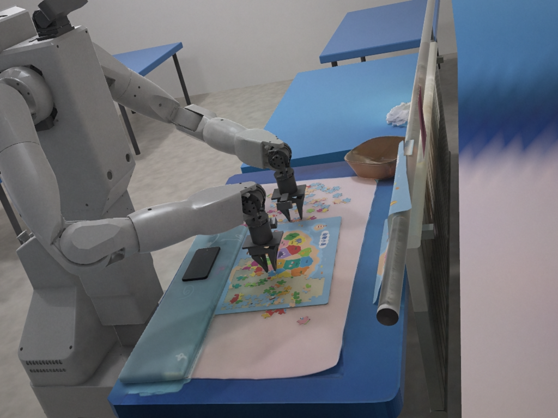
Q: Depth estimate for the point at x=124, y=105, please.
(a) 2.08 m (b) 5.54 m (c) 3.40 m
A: (a)
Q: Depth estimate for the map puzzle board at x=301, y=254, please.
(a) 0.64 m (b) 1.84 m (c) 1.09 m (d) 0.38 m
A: (b)
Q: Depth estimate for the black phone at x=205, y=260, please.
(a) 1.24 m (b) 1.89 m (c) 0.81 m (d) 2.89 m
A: (b)
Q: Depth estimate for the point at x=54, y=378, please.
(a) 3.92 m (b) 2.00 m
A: (b)
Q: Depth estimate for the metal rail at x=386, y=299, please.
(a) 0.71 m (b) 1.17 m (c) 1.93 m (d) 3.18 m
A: (b)
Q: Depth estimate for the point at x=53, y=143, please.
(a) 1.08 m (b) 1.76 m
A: (b)
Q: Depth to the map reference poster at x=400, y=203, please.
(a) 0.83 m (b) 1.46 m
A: (b)
